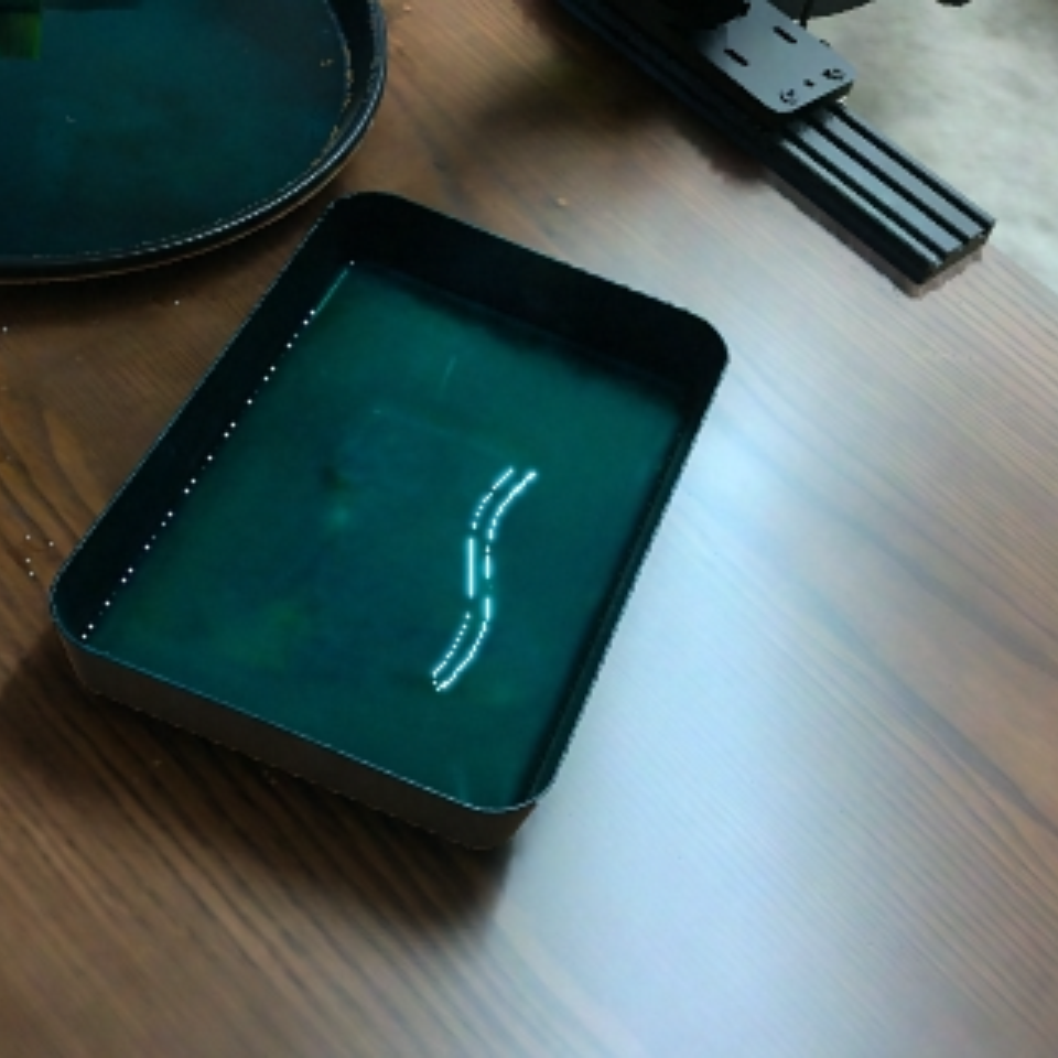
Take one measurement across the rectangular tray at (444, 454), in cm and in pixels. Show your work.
Physical span ≈ 18.9 cm
Edges: (175, 410), (628, 599)
Apparent span = √((628 − 175)² + (599 − 410)²) = 491 px
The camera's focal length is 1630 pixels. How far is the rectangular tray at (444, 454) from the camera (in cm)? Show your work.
Depth = focal length × physical span / apparent span = 1630 × 18.9 / 491 = 62.7 cm
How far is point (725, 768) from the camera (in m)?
0.619
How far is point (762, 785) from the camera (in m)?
0.618
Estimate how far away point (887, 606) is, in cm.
68.6
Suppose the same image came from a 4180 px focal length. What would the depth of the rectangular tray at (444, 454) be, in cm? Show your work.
Depth = focal length × physical span / apparent span = 4180 × 18.9 / 491 = 160.9 cm
